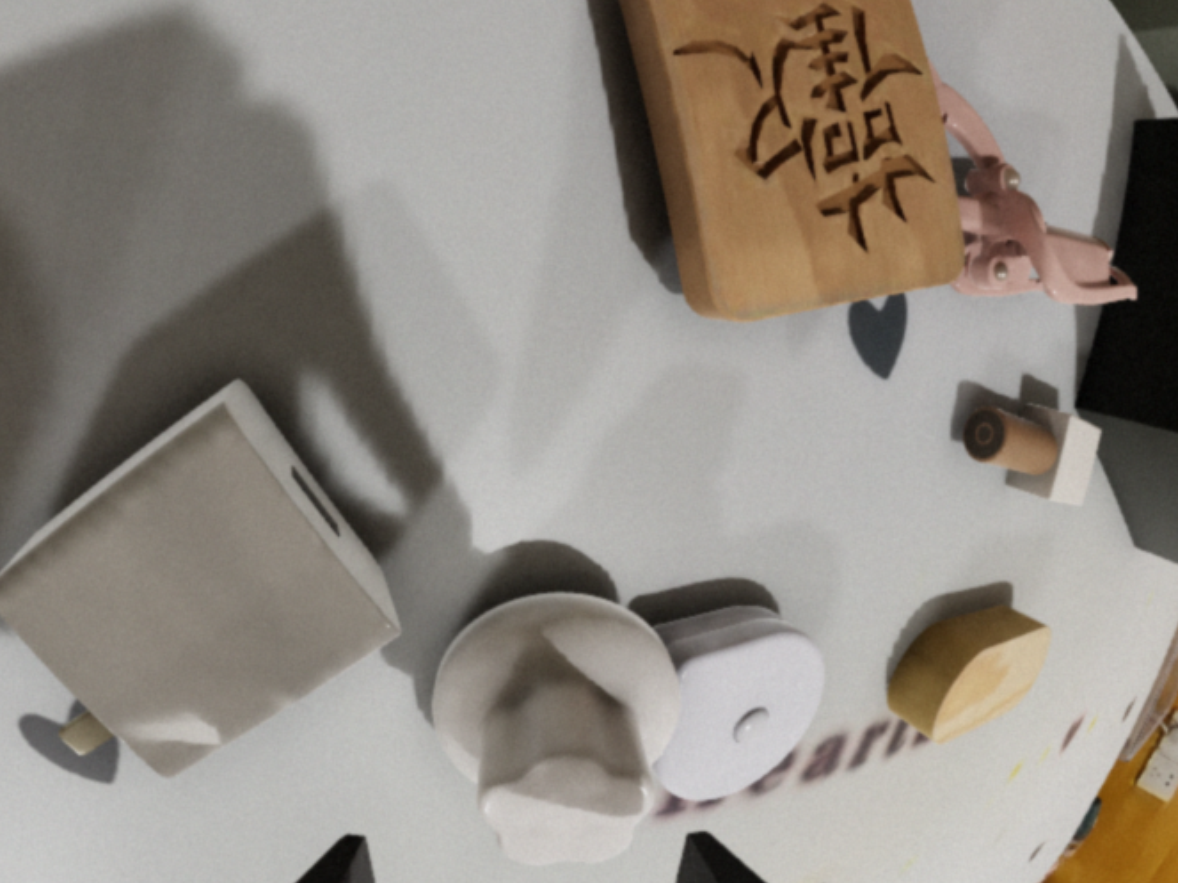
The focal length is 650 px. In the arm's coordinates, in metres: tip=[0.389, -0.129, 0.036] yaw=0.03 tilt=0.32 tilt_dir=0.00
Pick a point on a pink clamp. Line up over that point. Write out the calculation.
Pink clamp: at (995, 270)
Spot straight below the gripper: (504, 819)
Offset right in the image ≈ 0.135 m
Offset up in the image ≈ 0.092 m
Image right, in the arm's axes = (cos(yaw), sin(yaw)) = (cos(0.03), sin(0.03)) = (1.000, 0.030)
Image up, in the arm's axes = (-sin(yaw), cos(yaw)) = (-0.030, 1.000)
Move = offset right * image right + offset up * image up = 0.135 * (1.000, 0.030) + 0.092 * (-0.030, 1.000) = (0.132, 0.096) m
Goal = tip + move = (0.389, -0.129) + (0.132, 0.096) = (0.521, -0.033) m
Length of the move = sqrt(0.132^2 + 0.096^2) = 0.163 m
Lined up to begin with (within 0.02 m)? 0.163 >= 0.02, so no
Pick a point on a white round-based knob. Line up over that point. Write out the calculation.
White round-based knob: at (587, 734)
Spot straight below the gripper: (504, 819)
Offset right in the image ≈ 0.013 m
Offset up in the image ≈ 0.015 m
Image right, in the arm's axes = (cos(yaw), sin(yaw)) = (cos(0.03), sin(0.03)) = (1.000, 0.030)
Image up, in the arm's axes = (-sin(yaw), cos(yaw)) = (-0.030, 1.000)
Move = offset right * image right + offset up * image up = 0.013 * (1.000, 0.030) + 0.015 * (-0.030, 1.000) = (0.013, 0.015) m
Goal = tip + move = (0.389, -0.129) + (0.013, 0.015) = (0.402, -0.114) m
Length of the move = sqrt(0.013^2 + 0.015^2) = 0.01985 m
Lined up to begin with (within 0.02 m)? 0.01985 < 0.02, so yes
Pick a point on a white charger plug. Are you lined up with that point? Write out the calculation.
White charger plug: at (263, 619)
Spot straight below the gripper: (504, 819)
Offset right in the image ≈ -0.032 m
Offset up in the image ≈ 0.037 m
Image right, in the arm's axes = (cos(yaw), sin(yaw)) = (cos(0.03), sin(0.03)) = (1.000, 0.030)
Image up, in the arm's axes = (-sin(yaw), cos(yaw)) = (-0.030, 1.000)
Move = offset right * image right + offset up * image up = -0.032 * (1.000, 0.030) + 0.037 * (-0.030, 1.000) = (-0.033, 0.036) m
Goal = tip + move = (0.389, -0.129) + (-0.033, 0.036) = (0.356, -0.093) m
Length of the move = sqrt((-0.033)^2 + 0.036^2) = 0.049 m
Lined up (within 0.02 m)? 0.049 >= 0.02, so no
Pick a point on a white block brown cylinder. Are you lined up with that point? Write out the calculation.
White block brown cylinder: at (1070, 448)
Spot straight below the gripper: (504, 819)
Offset right in the image ≈ 0.206 m
Offset up in the image ≈ 0.038 m
Image right, in the arm's axes = (cos(yaw), sin(yaw)) = (cos(0.03), sin(0.03)) = (1.000, 0.030)
Image up, in the arm's axes = (-sin(yaw), cos(yaw)) = (-0.030, 1.000)
Move = offset right * image right + offset up * image up = 0.206 * (1.000, 0.030) + 0.038 * (-0.030, 1.000) = (0.205, 0.044) m
Goal = tip + move = (0.389, -0.129) + (0.205, 0.044) = (0.594, -0.085) m
Length of the move = sqrt(0.205^2 + 0.044^2) = 0.210 m
Lined up (within 0.02 m)? 0.210 >= 0.02, so no
